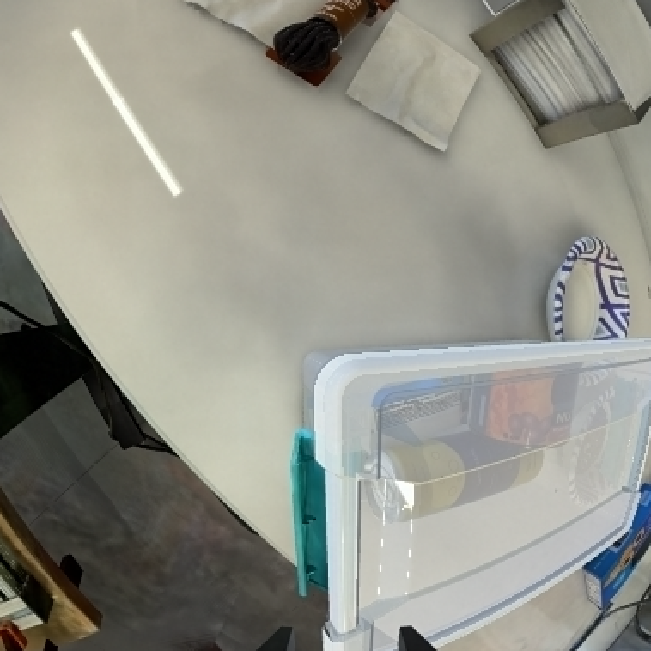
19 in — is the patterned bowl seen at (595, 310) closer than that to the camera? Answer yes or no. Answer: Yes
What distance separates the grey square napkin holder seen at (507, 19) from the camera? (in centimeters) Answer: 24.1 cm
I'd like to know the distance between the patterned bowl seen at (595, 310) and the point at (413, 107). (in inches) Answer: 11.5 in
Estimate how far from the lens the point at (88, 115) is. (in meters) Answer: 0.197 m
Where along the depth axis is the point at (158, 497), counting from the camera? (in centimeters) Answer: 103.1 cm
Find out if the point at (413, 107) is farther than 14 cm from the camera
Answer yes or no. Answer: Yes
